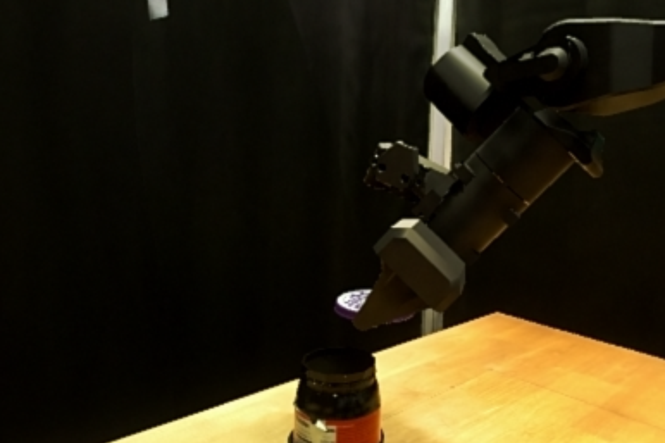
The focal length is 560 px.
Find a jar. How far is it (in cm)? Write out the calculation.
Location: (335, 397)
Edges: (292, 403), (380, 403)
Apparent span = 380 − 292 = 88 px
Physical span ≈ 7.0 cm
Depth = focal length × physical span / apparent span = 560 × 7.0 / 88 = 44.5 cm
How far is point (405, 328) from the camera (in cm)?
123.3
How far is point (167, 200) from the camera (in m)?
0.874
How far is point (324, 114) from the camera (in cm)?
101.1
